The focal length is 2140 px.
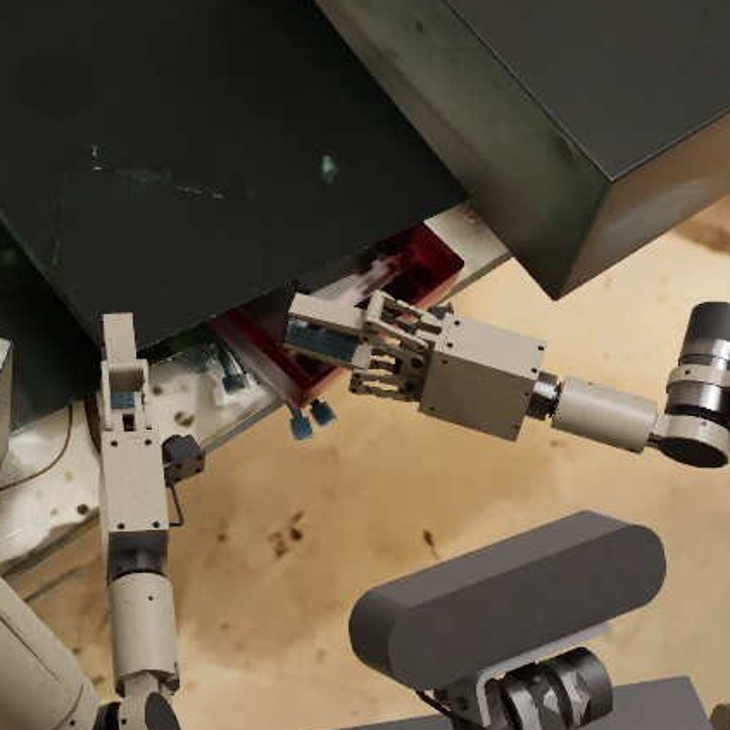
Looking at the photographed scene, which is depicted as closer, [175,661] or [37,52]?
[175,661]

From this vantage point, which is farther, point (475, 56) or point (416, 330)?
point (475, 56)

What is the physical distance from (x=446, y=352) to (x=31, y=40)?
465 mm

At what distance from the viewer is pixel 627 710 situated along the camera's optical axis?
3.969 feet

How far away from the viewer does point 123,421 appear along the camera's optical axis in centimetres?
147.4

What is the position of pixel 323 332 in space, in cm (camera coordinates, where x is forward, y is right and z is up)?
(175.4, -3.4, 2.7)

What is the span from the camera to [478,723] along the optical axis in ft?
3.351

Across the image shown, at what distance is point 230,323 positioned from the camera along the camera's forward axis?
1723 millimetres

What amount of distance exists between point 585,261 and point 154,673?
0.622 m

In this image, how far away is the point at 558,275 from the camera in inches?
71.66

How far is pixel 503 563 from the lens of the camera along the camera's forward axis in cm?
102.9

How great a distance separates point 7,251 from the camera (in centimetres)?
176.7

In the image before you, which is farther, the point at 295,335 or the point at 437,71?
the point at 437,71

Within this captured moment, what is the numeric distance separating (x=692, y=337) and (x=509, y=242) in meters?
0.247

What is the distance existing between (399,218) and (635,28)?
0.818ft

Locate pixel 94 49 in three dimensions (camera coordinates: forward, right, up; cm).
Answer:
(179.8, -22.8, 26.6)

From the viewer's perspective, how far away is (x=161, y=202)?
1.717 meters

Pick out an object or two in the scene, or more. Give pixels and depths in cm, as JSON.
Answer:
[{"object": "black computer case side panel", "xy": [216, 194], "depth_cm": 173.3}]
